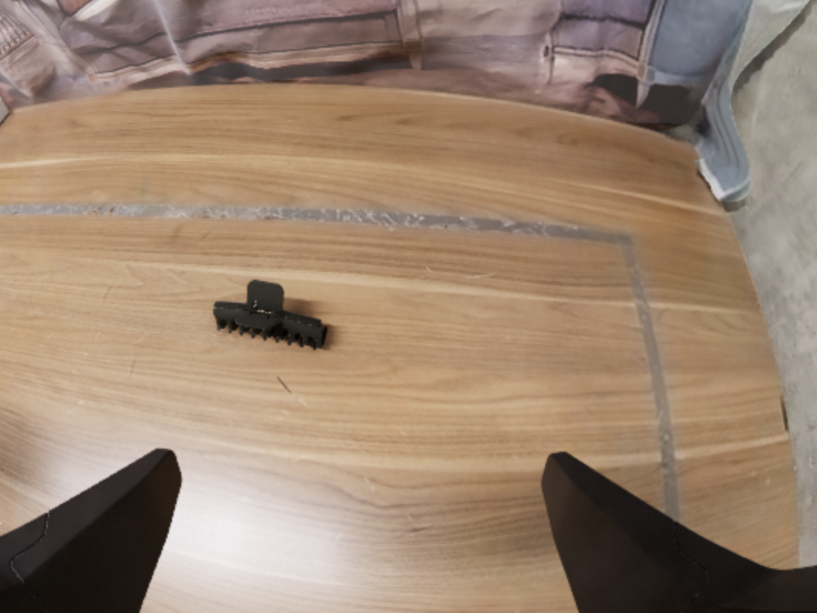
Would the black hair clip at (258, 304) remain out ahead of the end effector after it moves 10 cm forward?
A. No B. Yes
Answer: B. Yes
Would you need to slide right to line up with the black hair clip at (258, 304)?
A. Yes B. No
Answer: B. No
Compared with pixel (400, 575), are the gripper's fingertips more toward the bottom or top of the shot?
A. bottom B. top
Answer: B. top
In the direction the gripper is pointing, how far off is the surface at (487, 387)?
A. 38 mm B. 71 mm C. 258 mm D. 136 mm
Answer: C. 258 mm
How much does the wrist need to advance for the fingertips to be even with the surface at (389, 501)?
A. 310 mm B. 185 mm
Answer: B. 185 mm
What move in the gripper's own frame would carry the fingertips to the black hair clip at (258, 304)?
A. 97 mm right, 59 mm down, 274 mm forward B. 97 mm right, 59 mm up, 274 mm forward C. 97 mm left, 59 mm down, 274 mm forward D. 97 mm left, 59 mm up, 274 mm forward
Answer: C. 97 mm left, 59 mm down, 274 mm forward
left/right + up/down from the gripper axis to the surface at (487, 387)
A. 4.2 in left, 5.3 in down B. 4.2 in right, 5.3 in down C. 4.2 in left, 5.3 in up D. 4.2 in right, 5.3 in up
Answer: B. 4.2 in right, 5.3 in down
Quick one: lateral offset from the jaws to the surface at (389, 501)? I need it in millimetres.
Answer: 16 mm right
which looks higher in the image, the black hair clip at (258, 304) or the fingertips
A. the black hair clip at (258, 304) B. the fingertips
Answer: A. the black hair clip at (258, 304)
